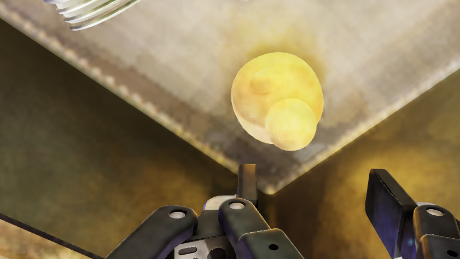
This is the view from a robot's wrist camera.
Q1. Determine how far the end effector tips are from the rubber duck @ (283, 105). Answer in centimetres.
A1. 8.3

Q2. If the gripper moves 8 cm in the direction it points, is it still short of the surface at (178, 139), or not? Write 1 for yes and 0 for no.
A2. 1

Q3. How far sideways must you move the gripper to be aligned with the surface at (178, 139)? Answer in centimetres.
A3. left 8.8

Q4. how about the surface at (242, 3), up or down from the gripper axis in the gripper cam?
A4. up

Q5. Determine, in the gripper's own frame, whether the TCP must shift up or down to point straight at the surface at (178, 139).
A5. down

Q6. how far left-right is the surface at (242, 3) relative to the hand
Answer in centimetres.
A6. left 3.3

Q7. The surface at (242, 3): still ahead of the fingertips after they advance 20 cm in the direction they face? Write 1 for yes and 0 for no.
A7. 0

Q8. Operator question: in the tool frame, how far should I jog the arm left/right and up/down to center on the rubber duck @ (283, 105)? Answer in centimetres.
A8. left 0.6 / up 1.8

